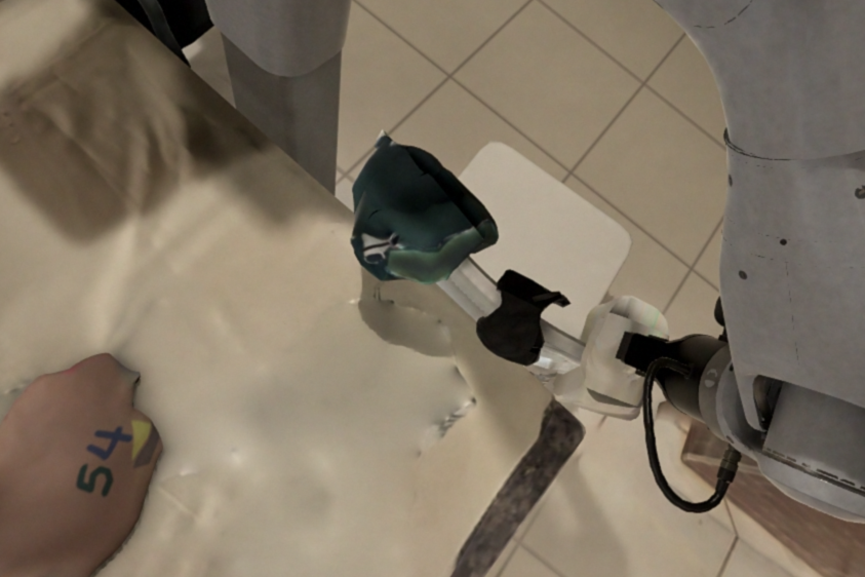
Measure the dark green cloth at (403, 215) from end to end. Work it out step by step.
Actual span ≈ 15.4 cm
Endpoints: (360, 172), (456, 268)
Span in the image = √((456 − 360)² + (268 − 172)²) = 136 px
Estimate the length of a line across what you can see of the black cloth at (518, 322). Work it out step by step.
Actual span ≈ 9.0 cm
Endpoints: (501, 357), (538, 283)
Span in the image = √((538 − 501)² + (357 − 283)²) = 83 px
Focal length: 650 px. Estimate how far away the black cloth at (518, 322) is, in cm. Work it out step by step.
Distance = focal length × actual span / span in the image = 650 × 9.0 / 83 = 70.5 cm
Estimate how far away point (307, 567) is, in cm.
70.3
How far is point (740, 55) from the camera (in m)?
0.26
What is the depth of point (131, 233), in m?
0.77
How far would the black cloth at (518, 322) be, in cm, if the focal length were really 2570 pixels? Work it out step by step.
Distance = focal length × actual span / span in the image = 2570 × 9.0 / 83 = 278.7 cm
